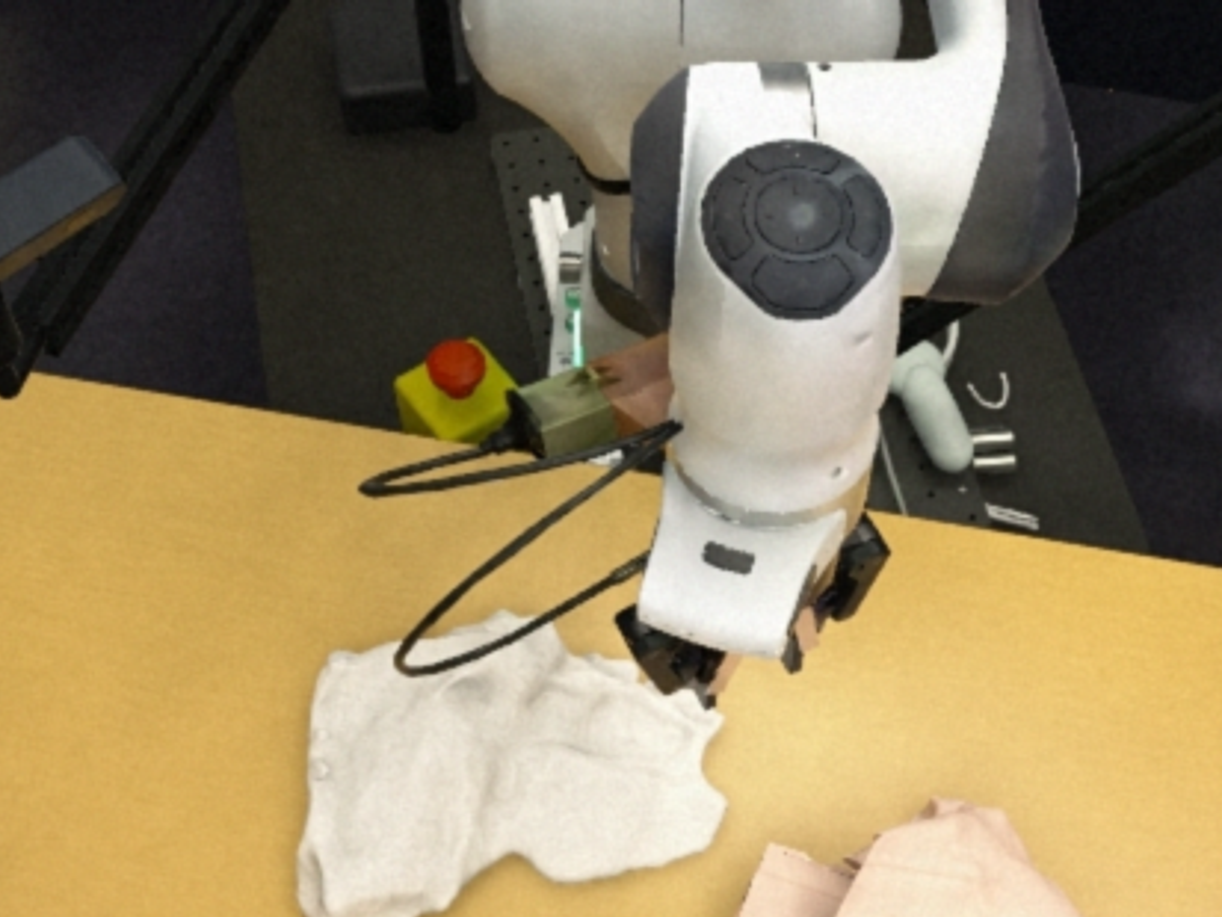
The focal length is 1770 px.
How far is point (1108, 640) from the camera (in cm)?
117.3
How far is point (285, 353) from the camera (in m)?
1.368
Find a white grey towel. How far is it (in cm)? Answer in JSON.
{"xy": [542, 776], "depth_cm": 107.4}
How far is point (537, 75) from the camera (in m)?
1.011
